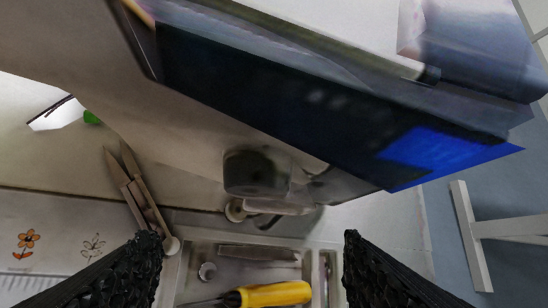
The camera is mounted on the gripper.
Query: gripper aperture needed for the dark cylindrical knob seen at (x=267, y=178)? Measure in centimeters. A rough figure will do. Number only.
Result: 5
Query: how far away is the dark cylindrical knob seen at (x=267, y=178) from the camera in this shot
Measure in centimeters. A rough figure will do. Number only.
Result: 18
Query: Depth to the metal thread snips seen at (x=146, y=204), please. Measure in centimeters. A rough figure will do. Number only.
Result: 25
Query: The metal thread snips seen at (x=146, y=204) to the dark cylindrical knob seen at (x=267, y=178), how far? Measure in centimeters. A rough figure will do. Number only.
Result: 14
